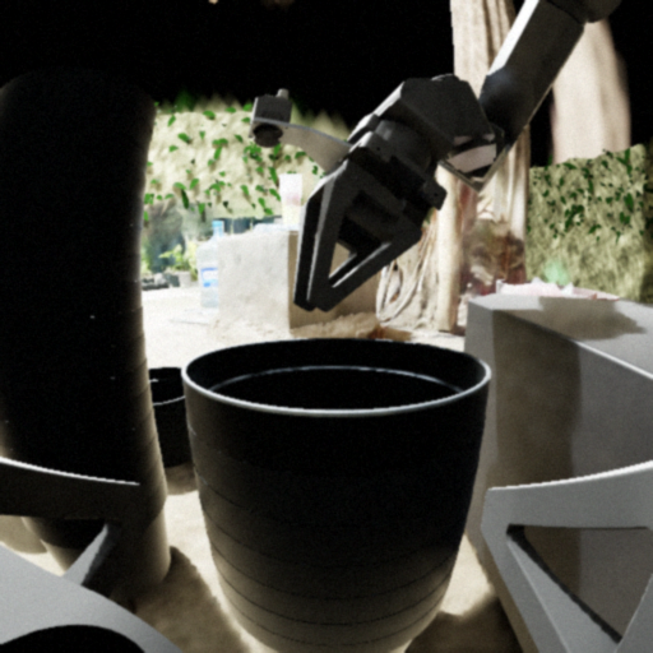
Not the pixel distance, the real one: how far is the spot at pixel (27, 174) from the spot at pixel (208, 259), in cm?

156.6 cm or so.

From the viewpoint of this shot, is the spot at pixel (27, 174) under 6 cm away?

No.

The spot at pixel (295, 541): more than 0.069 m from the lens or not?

Yes.

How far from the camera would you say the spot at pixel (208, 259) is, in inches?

Its depth is about 63.0 in.

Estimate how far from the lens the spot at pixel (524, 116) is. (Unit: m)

0.361 m.

